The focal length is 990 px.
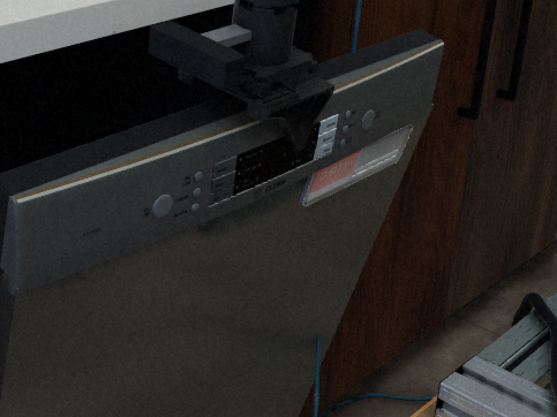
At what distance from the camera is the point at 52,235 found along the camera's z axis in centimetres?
77.5

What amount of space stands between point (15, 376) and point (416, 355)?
1210 mm

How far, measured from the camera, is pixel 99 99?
1.612m

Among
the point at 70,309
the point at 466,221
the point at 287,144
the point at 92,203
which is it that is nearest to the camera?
the point at 92,203

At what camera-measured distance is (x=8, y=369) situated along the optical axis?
32.91 inches

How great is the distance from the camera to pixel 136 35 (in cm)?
150.1

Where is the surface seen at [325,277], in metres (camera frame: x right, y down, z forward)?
(0.060, 0.087, 1.264)

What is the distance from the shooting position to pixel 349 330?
1608mm

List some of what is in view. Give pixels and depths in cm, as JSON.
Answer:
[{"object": "dirty sign", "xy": [364, 157], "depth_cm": 110.7}]

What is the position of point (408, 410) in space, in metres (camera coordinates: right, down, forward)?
(0.234, 0.363, 1.791)

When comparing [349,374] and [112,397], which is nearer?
[112,397]

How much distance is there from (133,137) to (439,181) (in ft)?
3.017

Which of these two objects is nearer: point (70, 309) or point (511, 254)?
point (70, 309)

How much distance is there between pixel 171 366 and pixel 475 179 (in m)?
0.871

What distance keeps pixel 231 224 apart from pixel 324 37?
15.56 inches

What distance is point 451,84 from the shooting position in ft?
5.215

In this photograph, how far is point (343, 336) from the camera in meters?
1.598

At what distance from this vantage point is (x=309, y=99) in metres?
0.925
